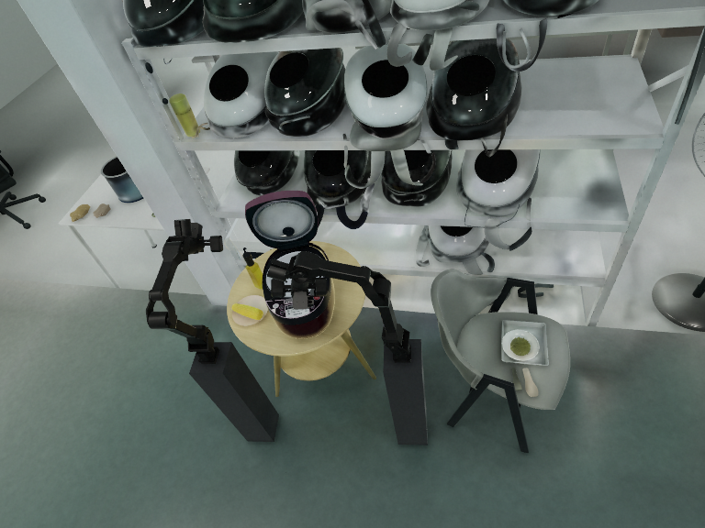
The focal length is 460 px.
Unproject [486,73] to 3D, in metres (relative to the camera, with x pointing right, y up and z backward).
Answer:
(0.492, 0.697, -1.692)

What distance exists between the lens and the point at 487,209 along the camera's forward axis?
2052 mm

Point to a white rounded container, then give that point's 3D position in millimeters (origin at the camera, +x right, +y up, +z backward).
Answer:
(377,123), at (95, 529, -1736)

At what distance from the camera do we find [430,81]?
2115mm

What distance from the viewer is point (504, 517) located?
1.951 m

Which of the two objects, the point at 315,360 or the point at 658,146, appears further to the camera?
the point at 315,360

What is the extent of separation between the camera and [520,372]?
189.2 centimetres

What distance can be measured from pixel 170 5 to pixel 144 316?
197.8 cm

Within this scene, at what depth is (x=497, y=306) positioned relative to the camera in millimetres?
2139

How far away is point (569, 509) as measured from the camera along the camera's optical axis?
6.350 feet

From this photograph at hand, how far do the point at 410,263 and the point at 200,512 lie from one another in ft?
5.184

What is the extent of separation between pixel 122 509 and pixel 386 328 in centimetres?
167.8

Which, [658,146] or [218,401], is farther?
[218,401]

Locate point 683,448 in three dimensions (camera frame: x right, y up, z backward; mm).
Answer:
(1446, -808, -2021)

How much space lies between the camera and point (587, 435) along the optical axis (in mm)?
2114

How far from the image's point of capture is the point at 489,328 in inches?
80.59

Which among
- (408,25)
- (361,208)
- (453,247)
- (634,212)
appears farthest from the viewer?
(453,247)

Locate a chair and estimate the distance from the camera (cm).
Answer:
[477, 341], 201.3 cm

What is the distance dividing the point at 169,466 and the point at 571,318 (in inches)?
90.19
